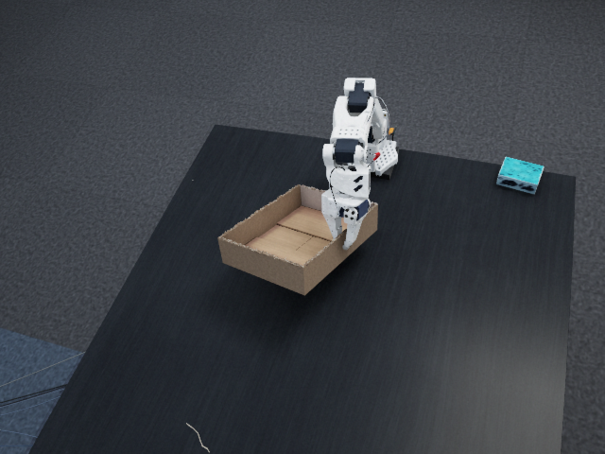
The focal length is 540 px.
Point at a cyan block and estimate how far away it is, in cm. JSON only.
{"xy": [509, 174], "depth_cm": 101.4}
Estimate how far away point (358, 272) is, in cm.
97.1
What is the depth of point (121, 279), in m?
1.584
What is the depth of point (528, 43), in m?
1.936
